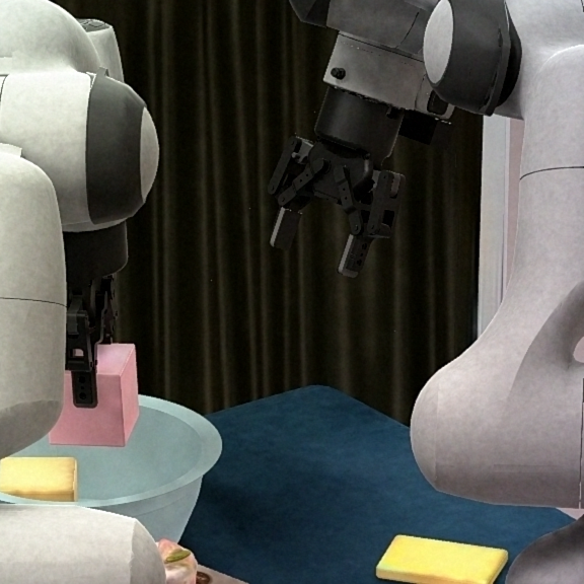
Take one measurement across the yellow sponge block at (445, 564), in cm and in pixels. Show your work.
True span ≈ 10.6 cm
Opposite edges: (383, 555), (499, 572)
Span in the image = sqrt((499 - 383)^2 + (572 - 555)^2) = 117 px
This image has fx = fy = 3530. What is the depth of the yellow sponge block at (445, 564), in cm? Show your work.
Distance from the camera = focal length * true span / span in the image = 3530 * 10.6 / 117 = 319.8 cm
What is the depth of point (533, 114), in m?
2.69
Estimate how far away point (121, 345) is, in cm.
315.7
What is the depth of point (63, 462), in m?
3.26
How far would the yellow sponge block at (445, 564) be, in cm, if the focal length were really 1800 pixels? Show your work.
Distance from the camera = focal length * true span / span in the image = 1800 * 10.6 / 117 = 163.1 cm
